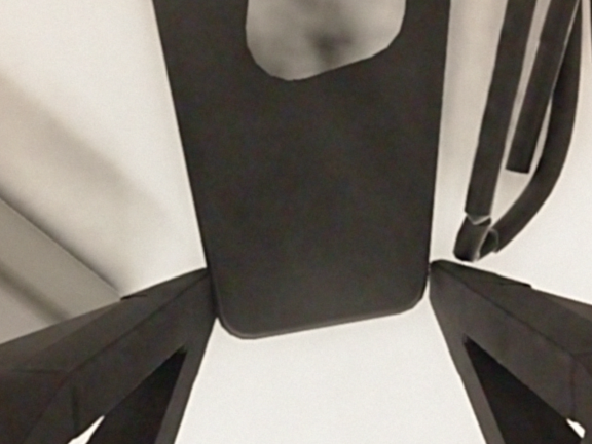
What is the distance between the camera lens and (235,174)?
0.505 feet

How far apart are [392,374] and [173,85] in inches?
4.22

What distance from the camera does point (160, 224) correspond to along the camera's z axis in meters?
0.192

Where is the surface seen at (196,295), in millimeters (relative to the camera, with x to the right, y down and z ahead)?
(-22, 16, 150)

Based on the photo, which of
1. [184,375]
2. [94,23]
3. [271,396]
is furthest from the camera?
[271,396]

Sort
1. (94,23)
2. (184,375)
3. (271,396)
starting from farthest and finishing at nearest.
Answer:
(271,396) > (94,23) > (184,375)

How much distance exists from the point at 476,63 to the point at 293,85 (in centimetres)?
5.9

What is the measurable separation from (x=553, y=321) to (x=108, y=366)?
0.235 ft

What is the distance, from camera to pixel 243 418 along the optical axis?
0.672 feet

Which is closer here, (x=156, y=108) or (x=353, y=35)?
(x=353, y=35)

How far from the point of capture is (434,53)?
148mm

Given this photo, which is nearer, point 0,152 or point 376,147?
point 376,147

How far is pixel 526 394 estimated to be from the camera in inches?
5.31

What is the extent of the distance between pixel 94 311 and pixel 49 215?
7.4 centimetres

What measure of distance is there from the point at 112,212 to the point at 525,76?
0.119 m

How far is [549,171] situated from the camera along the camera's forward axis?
154 millimetres

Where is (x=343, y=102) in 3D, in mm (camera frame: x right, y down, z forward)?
(11, -26, 151)

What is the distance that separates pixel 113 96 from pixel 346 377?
0.105 meters

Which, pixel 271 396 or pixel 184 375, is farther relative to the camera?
pixel 271 396

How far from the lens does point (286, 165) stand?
153 mm

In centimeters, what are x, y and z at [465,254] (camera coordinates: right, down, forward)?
(3.8, 0.7, 15.1)

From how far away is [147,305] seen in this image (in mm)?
130

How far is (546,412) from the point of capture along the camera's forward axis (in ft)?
0.433
